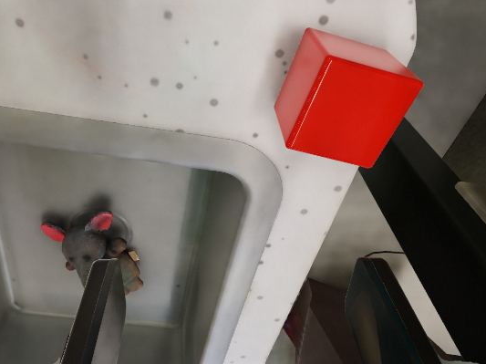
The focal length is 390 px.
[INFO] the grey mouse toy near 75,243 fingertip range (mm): 172
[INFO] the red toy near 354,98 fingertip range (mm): 58
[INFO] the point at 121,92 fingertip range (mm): 75
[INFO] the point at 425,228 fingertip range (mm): 374
